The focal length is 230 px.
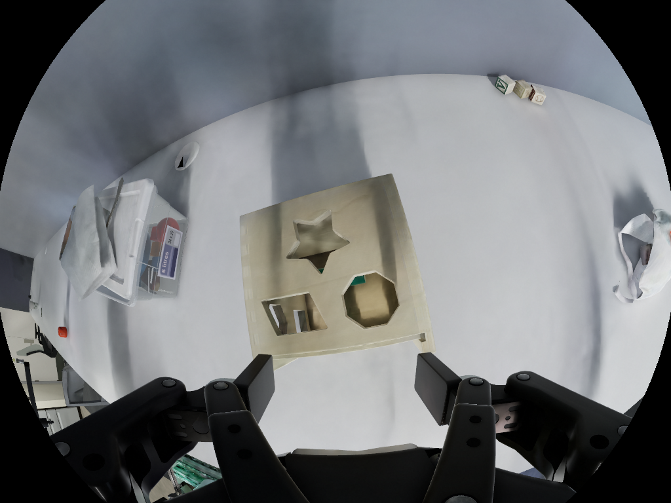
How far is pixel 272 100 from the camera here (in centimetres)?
43.2

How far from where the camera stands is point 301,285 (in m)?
0.174

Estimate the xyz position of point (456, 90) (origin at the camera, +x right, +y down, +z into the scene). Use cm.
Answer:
(23.9, -31.9, 34.4)

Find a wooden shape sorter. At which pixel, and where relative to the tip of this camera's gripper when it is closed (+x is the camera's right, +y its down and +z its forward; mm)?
(370, 236), offset (21, -74, 56)

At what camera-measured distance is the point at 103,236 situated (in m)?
0.286

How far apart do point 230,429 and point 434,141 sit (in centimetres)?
40.6

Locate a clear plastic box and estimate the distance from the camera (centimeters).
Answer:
(164,264), 33.4 centimeters

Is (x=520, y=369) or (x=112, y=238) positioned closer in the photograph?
(x=520, y=369)

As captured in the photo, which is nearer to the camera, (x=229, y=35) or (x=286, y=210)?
(x=286, y=210)

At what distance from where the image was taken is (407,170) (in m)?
0.326

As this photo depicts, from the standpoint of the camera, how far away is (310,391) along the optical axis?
0.932ft

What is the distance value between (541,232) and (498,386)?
0.327 m

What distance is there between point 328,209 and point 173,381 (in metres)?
0.156

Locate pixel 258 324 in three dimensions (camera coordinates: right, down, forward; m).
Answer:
(-0.061, 0.058, 0.174)

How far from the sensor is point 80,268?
245 mm

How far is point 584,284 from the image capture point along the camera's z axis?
220 mm

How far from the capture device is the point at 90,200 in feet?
0.851

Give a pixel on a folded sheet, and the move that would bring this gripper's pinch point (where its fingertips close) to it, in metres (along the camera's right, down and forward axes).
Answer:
(88, 228), offset (-0.457, -0.106, 0.141)

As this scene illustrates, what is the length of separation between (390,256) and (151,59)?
550 mm

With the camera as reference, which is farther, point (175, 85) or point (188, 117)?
point (188, 117)
